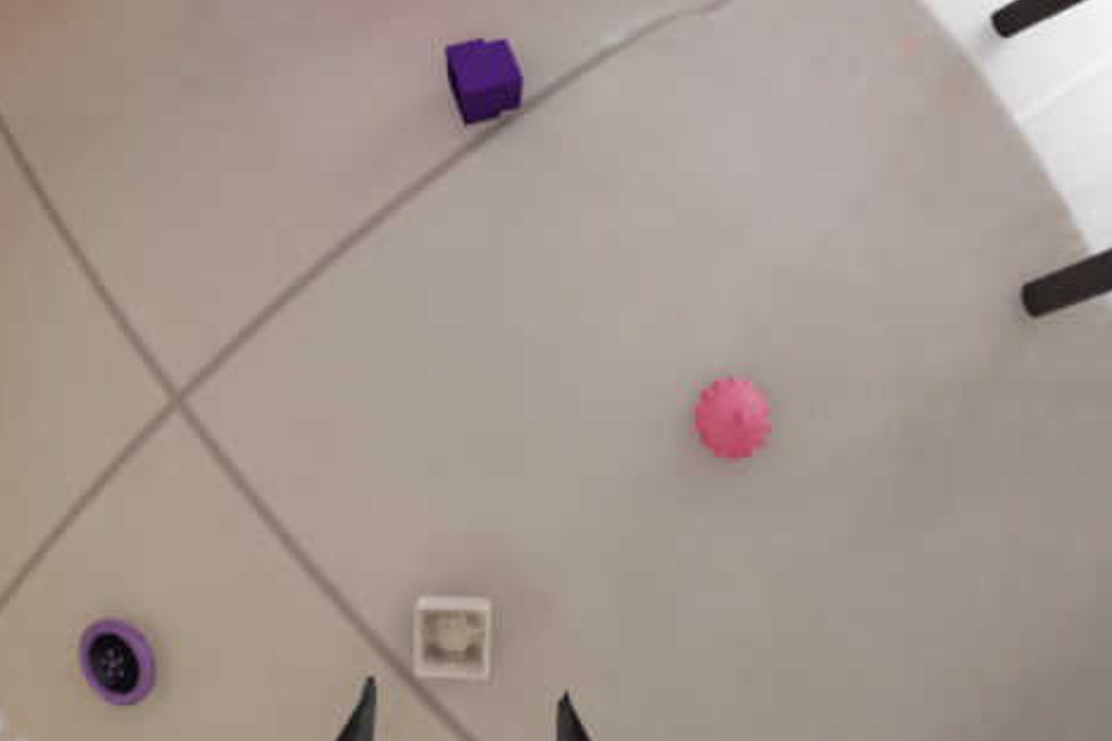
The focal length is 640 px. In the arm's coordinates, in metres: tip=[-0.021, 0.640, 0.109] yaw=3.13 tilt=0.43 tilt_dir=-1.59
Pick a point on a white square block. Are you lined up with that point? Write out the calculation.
White square block: at (458, 630)
Going straight down, the gripper lands at: (469, 636)
Error right in the image ≈ -0.003 m
Error up in the image ≈ 0.001 m
Image right, in the arm's axes = (cos(yaw), sin(yaw)) = (cos(3.13), sin(3.13)) = (-1.000, 0.012)
Image up, in the arm's axes = (-sin(yaw), cos(yaw)) = (-0.012, -1.000)
Move = error right · image right + error up · image up = -0.003 · (-1.000, 0.012) + 0.001 · (-0.012, -1.000) = (0.003, -0.001) m
Goal = tip + move = (-0.021, 0.640) + (0.003, -0.001) = (-0.018, 0.639) m
Distance to move = √(0.003² + (-0.001)²) = 0.003 m
Lined up (within 0.02 m)? 0.003 < 0.02, so yes
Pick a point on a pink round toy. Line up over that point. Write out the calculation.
Pink round toy: at (732, 430)
Going straight down, the gripper lands at: (469, 636)
Error right in the image ≈ 0.081 m
Error up in the image ≈ 0.060 m
Image right, in the arm's axes = (cos(yaw), sin(yaw)) = (cos(3.13), sin(3.13)) = (-1.000, 0.012)
Image up, in the arm's axes = (-sin(yaw), cos(yaw)) = (-0.012, -1.000)
Move = error right · image right + error up · image up = 0.081 · (-1.000, 0.012) + 0.060 · (-0.012, -1.000) = (-0.082, -0.059) m
Goal = tip + move = (-0.021, 0.640) + (-0.082, -0.059) = (-0.103, 0.581) m
Distance to move = √((-0.082)² + (-0.059)²) = 0.101 m
Lined up already (within 0.02 m)? 0.101 ≥ 0.02, so no
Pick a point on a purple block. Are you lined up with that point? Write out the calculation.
Purple block: at (501, 84)
Going straight down, the gripper lands at: (469, 636)
Error right in the image ≈ 0.011 m
Error up in the image ≈ 0.168 m
Image right, in the arm's axes = (cos(yaw), sin(yaw)) = (cos(3.13), sin(3.13)) = (-1.000, 0.012)
Image up, in the arm's axes = (-sin(yaw), cos(yaw)) = (-0.012, -1.000)
Move = error right · image right + error up · image up = 0.011 · (-1.000, 0.012) + 0.168 · (-0.012, -1.000) = (-0.013, -0.168) m
Goal = tip + move = (-0.021, 0.640) + (-0.013, -0.168) = (-0.034, 0.472) m
Distance to move = √((-0.013)² + (-0.168)²) = 0.169 m
Lined up (within 0.02 m)? 0.169 ≥ 0.02, so no
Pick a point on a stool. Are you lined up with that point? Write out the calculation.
Stool: at (1025, 5)
Going straight down, the gripper lands at: (469, 636)
Error right in the image ≈ 0.269 m
Error up in the image ≈ 0.271 m
Image right, in the arm's axes = (cos(yaw), sin(yaw)) = (cos(3.13), sin(3.13)) = (-1.000, 0.012)
Image up, in the arm's axes = (-sin(yaw), cos(yaw)) = (-0.012, -1.000)
Move = error right · image right + error up · image up = 0.269 · (-1.000, 0.012) + 0.271 · (-0.012, -1.000) = (-0.272, -0.268) m
Goal = tip + move = (-0.021, 0.640) + (-0.272, -0.268) = (-0.293, 0.372) m
Distance to move = √((-0.272)² + (-0.268)²) = 0.382 m
Lined up (within 0.02 m)? 0.382 ≥ 0.02, so no
